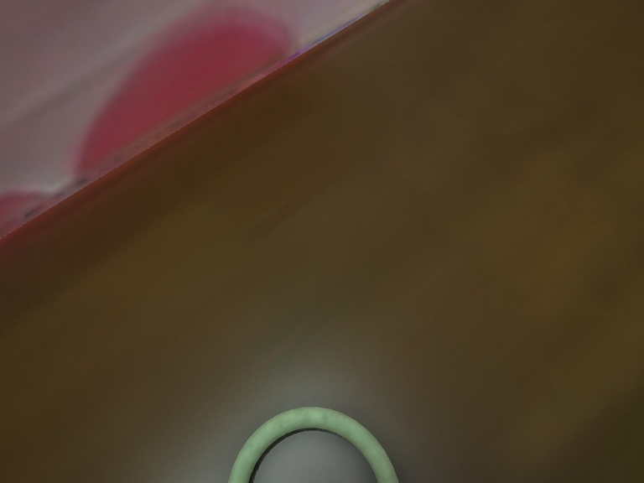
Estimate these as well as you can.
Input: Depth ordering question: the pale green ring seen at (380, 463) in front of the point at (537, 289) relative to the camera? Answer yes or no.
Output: Yes
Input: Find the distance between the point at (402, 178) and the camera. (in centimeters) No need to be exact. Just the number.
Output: 17
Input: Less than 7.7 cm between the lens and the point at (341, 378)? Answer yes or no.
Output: No
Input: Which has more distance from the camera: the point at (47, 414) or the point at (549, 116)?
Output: point at (549, 116)
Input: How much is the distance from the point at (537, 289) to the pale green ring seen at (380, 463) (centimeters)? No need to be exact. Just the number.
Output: 7
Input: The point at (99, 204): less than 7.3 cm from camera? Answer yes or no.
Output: No
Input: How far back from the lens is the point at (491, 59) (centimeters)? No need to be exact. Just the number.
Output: 19
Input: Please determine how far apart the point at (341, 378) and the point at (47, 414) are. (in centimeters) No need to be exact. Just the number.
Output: 8
